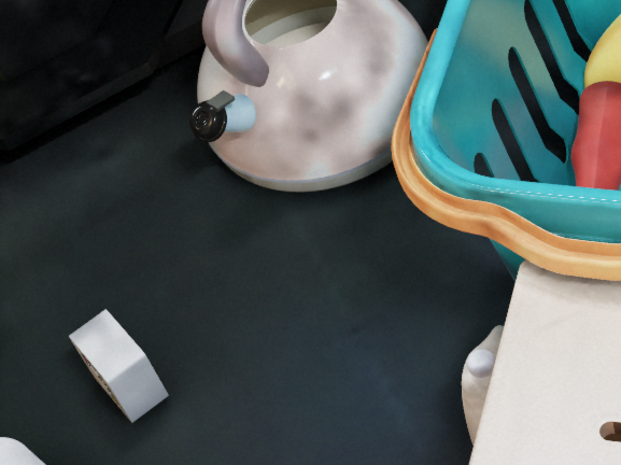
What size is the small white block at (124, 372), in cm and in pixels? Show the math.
Real size ≈ 5.0 cm
Edge pixels: (87, 322), (151, 408)
Size in the image = sqrt((151 - 87)^2 + (408 - 322)^2) = 107 px
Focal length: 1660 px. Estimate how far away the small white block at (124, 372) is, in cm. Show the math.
Depth = focal length * real size / size in the image = 1660 * 5.0 / 107 = 77.6 cm
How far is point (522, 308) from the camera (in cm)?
63.5
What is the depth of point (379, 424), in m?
0.745
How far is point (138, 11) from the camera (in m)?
0.903
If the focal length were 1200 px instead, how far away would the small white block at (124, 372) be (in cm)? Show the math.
Depth = focal length * real size / size in the image = 1200 * 5.0 / 107 = 56.1 cm
